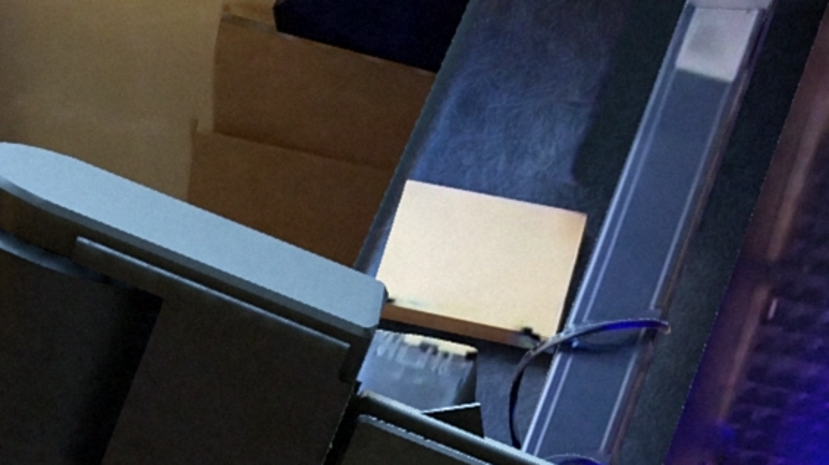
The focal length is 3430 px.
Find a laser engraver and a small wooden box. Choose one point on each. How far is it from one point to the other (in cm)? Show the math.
Laser engraver: at (655, 222), depth ≈ 162.7 cm
Small wooden box: at (515, 264), depth ≈ 170.1 cm
Gap across the image ≈ 5.8 cm
Depth gap = 170.1 − 162.7 = 7.4 cm
Distance = √(gap across the image² + depth gap²) = √(5.8² + 7.4²) = 9.4 cm
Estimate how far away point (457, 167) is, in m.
1.759
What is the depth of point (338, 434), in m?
1.278
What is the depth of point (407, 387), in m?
1.608
